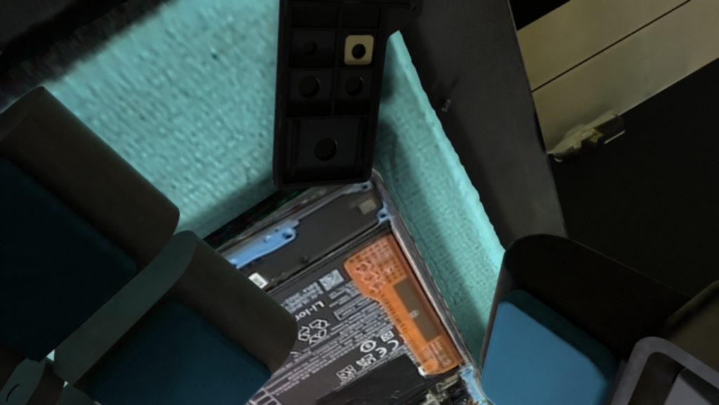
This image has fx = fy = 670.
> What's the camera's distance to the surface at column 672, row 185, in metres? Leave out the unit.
1.19
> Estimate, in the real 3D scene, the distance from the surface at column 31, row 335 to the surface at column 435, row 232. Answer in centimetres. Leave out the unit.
13
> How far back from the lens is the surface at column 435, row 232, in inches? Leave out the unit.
8
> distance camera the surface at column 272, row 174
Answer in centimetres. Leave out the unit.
15
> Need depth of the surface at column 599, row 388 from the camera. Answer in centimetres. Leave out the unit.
9
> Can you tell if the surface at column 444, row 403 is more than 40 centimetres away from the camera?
No
